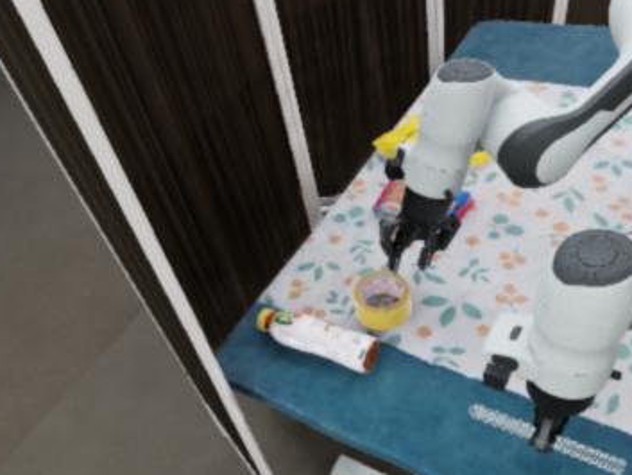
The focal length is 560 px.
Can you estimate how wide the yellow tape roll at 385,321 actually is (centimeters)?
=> 9.3
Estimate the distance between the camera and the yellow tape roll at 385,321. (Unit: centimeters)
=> 96.4
